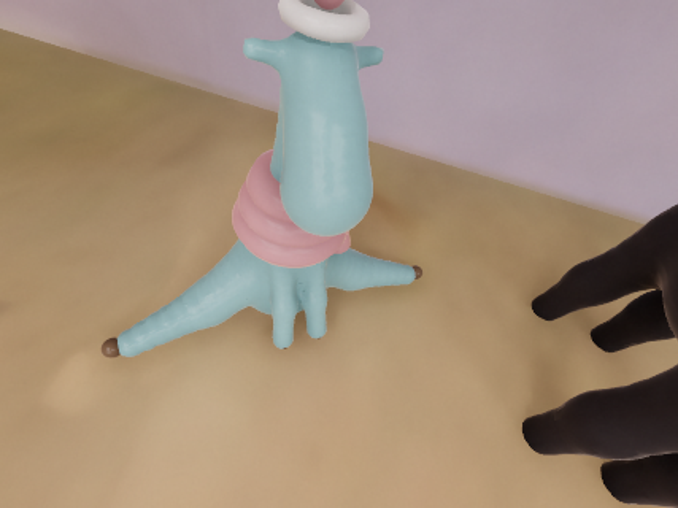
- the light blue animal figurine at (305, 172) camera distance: 64 millimetres.
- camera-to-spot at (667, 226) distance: 111 millimetres.
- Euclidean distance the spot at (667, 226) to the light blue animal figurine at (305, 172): 124 millimetres.
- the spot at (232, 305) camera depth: 109 millimetres.
